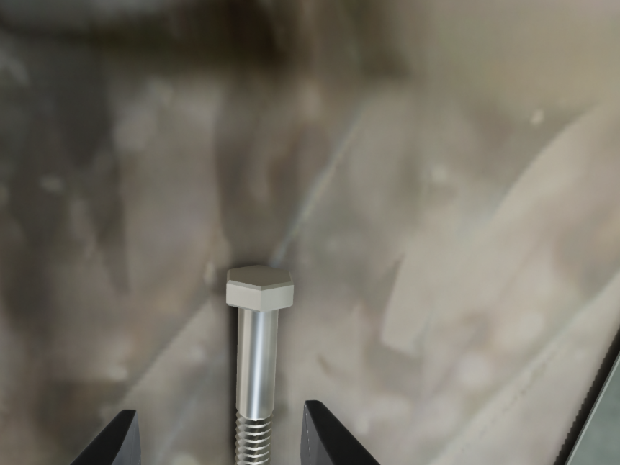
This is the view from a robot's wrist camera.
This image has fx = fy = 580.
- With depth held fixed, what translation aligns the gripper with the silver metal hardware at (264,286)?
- 0.9 centimeters right, then 2.9 centimeters up
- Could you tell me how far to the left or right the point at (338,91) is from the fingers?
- 2.4 centimeters right
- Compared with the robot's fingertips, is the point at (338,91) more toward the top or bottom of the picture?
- top
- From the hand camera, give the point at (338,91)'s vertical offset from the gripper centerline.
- 5.9 centimeters up
